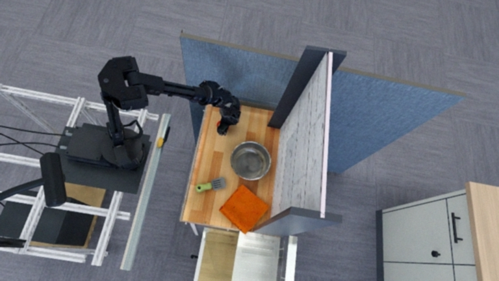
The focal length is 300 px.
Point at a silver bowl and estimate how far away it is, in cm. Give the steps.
Location: (256, 166)
Edge pixels: (230, 160), (270, 160)
Size in the image = 270 - 230 = 40 px
True size ~ 12.0 cm
Distance = focal length * true size / size in the image = 300 * 12.0 / 40 = 90.0 cm
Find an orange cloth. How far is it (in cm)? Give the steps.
Location: (242, 209)
Edge pixels: (230, 197), (257, 221)
Size in the image = sqrt((257 - 230)**2 + (221 - 197)**2) = 36 px
True size ~ 10.6 cm
Distance = focal length * true size / size in the image = 300 * 10.6 / 36 = 88.3 cm
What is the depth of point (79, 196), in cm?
130.3
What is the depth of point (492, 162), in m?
1.768
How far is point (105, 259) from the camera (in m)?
1.307
